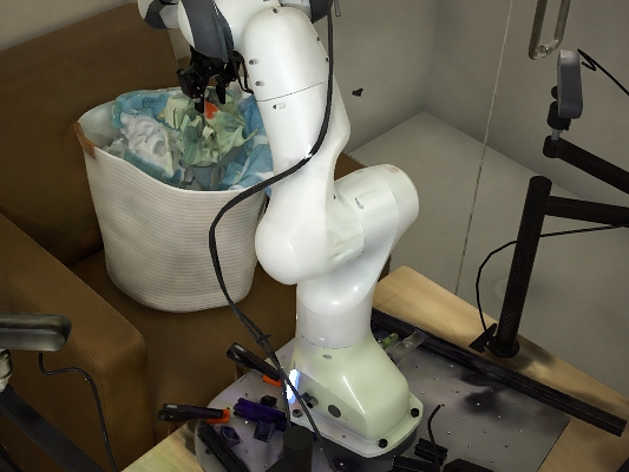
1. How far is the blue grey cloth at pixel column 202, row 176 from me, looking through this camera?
2.11m
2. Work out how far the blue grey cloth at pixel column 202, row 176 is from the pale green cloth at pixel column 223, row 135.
0.10m
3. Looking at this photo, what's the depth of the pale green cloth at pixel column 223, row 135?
2.14m
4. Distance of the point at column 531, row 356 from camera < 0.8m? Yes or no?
No
